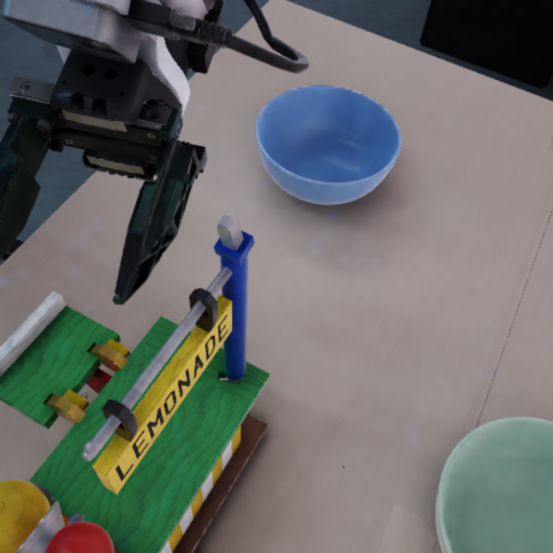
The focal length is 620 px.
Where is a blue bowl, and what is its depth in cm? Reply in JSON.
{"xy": [348, 159], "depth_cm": 60.5}
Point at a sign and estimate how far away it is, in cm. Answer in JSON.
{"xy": [149, 421], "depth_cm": 26.6}
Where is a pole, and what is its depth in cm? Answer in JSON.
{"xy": [231, 262], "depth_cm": 27.5}
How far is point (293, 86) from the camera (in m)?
0.677
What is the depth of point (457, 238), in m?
0.565
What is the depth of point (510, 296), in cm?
53.0
